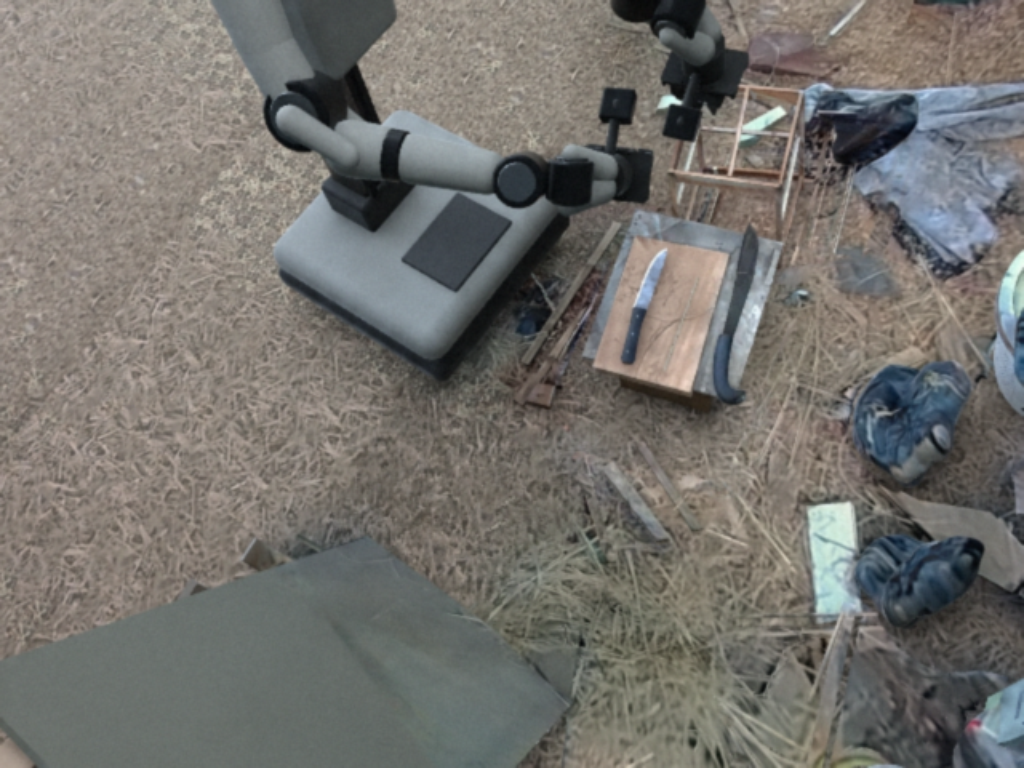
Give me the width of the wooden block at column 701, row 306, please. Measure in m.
0.19

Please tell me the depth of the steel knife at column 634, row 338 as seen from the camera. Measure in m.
1.75

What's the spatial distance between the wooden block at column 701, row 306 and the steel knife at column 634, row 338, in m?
0.14

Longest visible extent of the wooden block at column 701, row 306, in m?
0.29

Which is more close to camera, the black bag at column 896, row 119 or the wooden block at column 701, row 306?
wooden block

